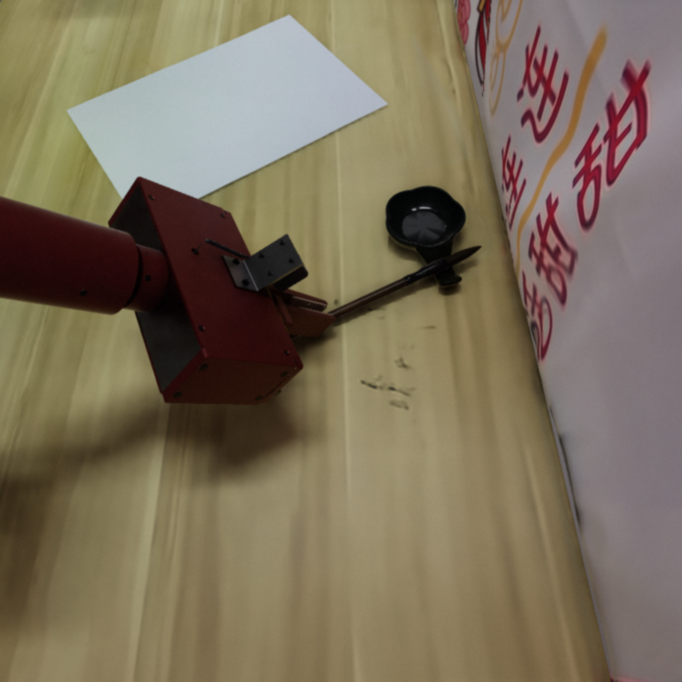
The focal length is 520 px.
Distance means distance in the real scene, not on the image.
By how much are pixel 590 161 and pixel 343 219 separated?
25.5 cm

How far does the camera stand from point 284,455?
38.5 centimetres

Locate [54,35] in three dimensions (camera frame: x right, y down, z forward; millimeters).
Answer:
(-359, -382, 656)

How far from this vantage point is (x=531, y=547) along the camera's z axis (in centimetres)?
34.7

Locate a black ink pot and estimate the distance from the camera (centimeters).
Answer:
[417,228], 47.2 centimeters

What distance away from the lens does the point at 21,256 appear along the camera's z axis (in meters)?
0.232

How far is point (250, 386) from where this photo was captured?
311 millimetres

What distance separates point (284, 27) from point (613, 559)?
64.5 centimetres

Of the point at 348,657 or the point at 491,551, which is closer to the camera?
the point at 348,657

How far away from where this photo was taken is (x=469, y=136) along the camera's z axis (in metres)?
0.533

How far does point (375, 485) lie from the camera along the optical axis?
0.371 meters

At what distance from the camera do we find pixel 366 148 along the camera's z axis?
0.532 meters

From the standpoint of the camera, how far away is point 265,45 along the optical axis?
2.034 ft

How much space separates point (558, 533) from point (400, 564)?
10.8cm

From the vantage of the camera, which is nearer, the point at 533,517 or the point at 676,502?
the point at 676,502

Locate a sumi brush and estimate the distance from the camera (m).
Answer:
(437,267), 0.435 m

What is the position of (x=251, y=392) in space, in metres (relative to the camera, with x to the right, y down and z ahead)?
(-0.054, 0.032, 0.318)

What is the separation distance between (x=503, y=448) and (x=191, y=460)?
0.228 m

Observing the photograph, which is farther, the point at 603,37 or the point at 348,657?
the point at 348,657
